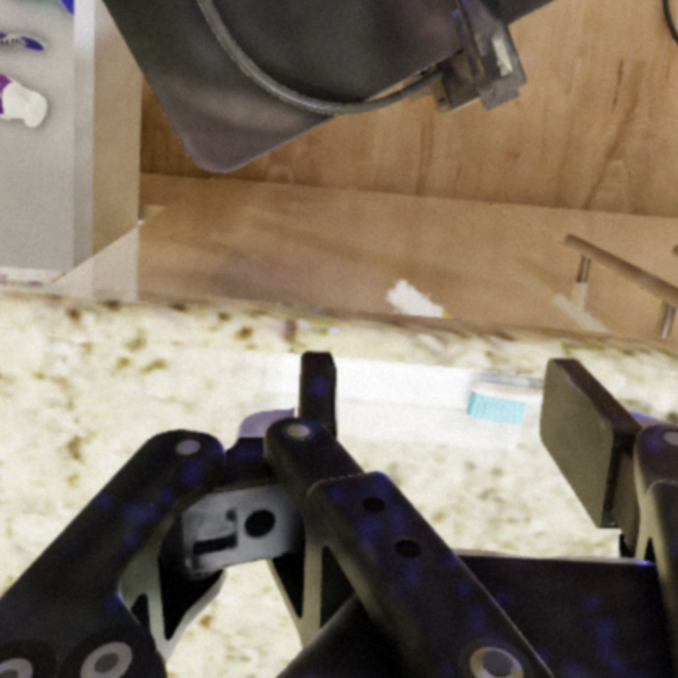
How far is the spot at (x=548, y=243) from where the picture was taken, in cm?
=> 70.5 centimeters
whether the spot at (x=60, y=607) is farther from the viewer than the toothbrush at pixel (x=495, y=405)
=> no
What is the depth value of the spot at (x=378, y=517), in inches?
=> 3.5 inches
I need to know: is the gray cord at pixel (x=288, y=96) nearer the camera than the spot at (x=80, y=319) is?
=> no
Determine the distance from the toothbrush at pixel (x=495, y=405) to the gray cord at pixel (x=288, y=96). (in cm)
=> 18.0 centimeters
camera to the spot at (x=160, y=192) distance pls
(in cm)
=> 79.9 centimeters
